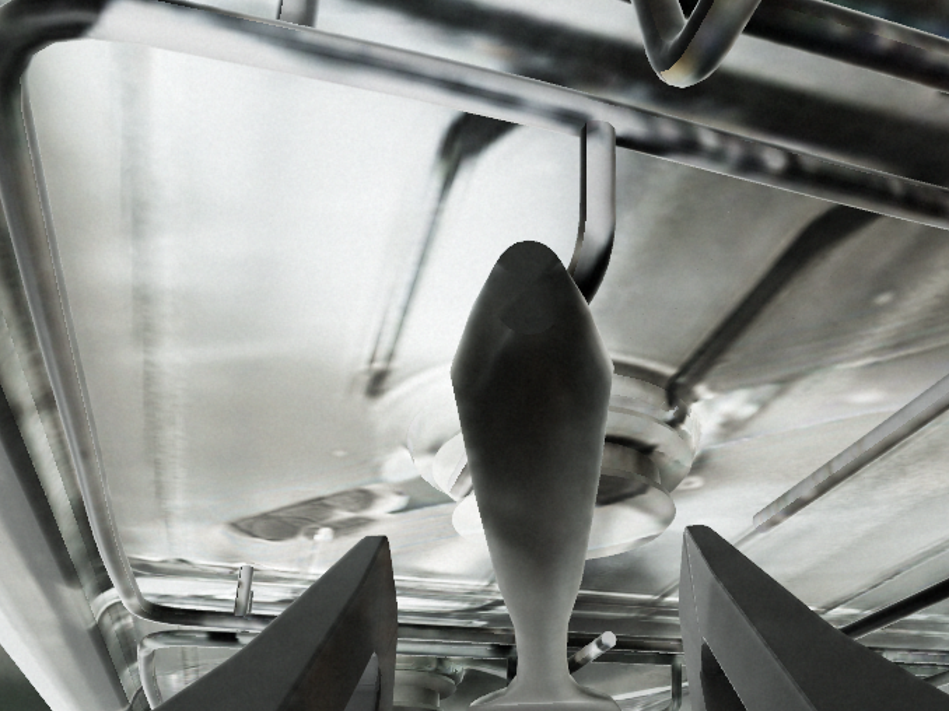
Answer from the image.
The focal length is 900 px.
(1) Would pixel <893, 161> remain out ahead of the end effector after it moves 2.7 cm forward?
A: Yes B: No
Solution: A
(2) For pixel <893, 161>, what's the left/right correction for the gripper?
A: 5.7 cm left B: 5.7 cm right
Solution: B
(3) Please report the up or down distance, in the wrist camera image, between the gripper's pointing line and pixel <893, 161>.
A: 3.8 cm down B: 3.8 cm up
Solution: B
